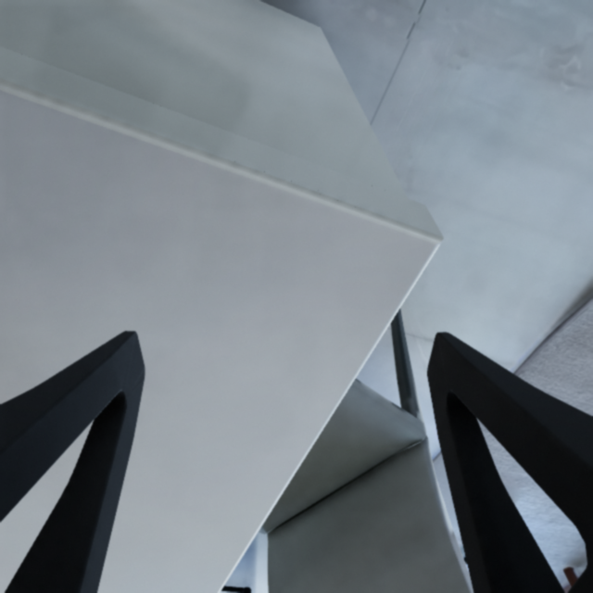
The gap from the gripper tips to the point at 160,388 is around eighteen centimetres.
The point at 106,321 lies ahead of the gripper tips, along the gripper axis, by eleven centimetres.
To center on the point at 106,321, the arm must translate left.
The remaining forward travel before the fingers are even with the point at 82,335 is eleven centimetres.
